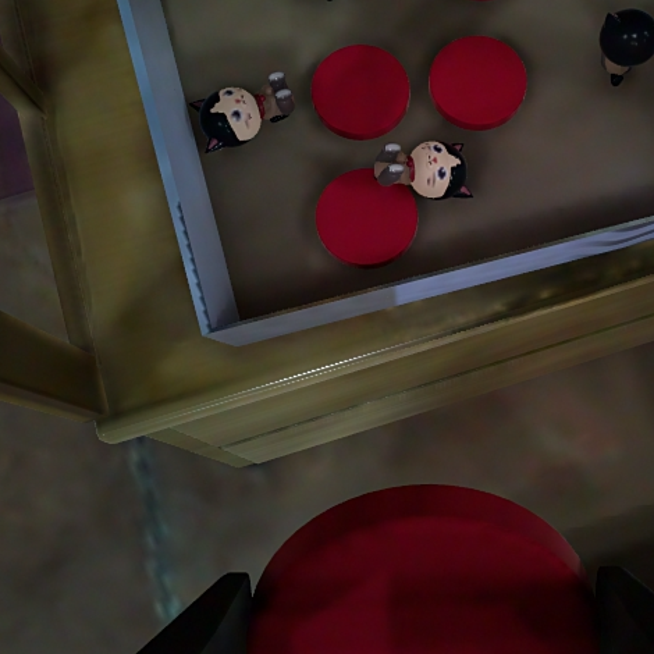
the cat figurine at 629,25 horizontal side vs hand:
Right.
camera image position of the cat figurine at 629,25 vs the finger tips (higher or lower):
Higher.
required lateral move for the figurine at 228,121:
Left.
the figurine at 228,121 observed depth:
37.6 centimeters.
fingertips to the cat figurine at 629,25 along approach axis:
29.4 centimeters.
